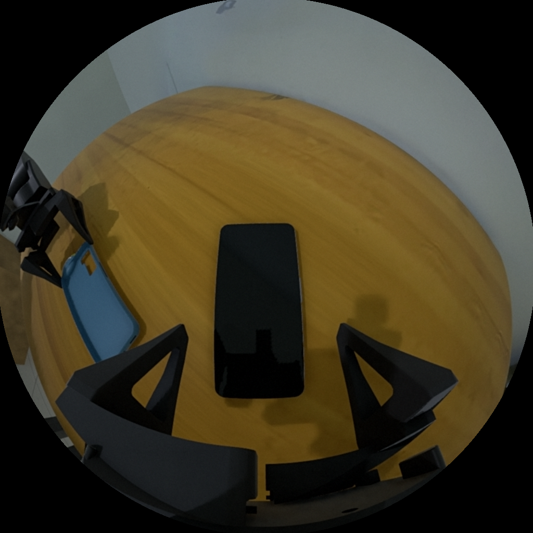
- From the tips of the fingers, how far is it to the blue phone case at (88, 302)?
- roughly 219 millimetres
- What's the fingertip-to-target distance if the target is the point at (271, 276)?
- roughly 61 millimetres
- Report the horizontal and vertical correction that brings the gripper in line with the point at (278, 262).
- right by 15 millimetres, up by 19 millimetres
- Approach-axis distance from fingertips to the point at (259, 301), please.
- roughly 45 millimetres
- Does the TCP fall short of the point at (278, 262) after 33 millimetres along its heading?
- yes
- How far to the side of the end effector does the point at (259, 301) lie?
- left by 2 millimetres
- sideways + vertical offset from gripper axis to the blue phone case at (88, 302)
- left by 214 millimetres, down by 18 millimetres
